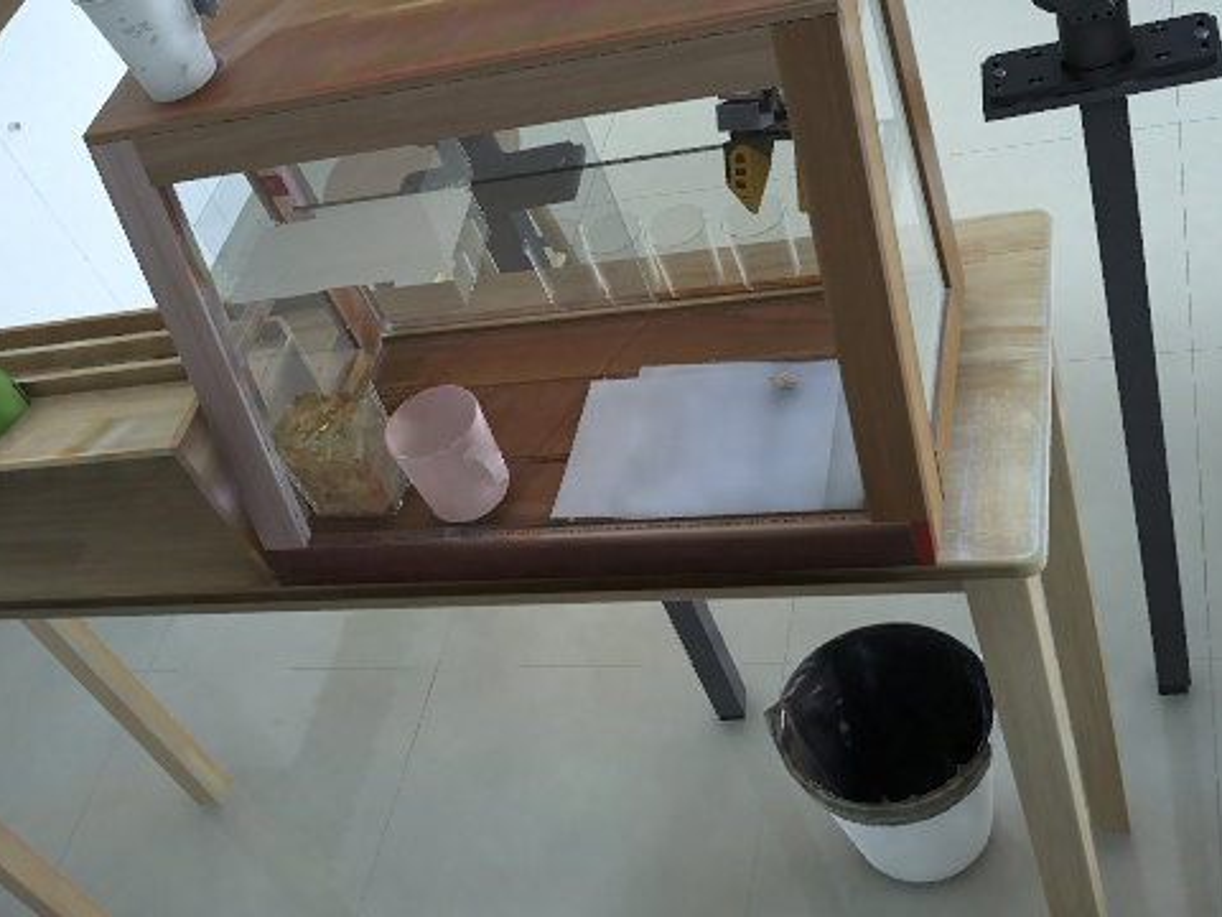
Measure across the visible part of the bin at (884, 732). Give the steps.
Actual size ≈ 31.9 cm
Opposite edges: (820, 647), (990, 830)
Size in the image = √((990 - 820)² + (830 - 647)²) = 250 px
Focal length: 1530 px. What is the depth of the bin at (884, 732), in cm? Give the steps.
Depth = focal length · actual size / size in the image = 1530 · 31.9 / 250 = 195.2 cm
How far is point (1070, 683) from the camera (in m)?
1.761
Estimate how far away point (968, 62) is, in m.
3.204
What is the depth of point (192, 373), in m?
1.239
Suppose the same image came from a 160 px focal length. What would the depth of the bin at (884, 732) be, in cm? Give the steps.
Depth = focal length · actual size / size in the image = 160 · 31.9 / 250 = 20.4 cm
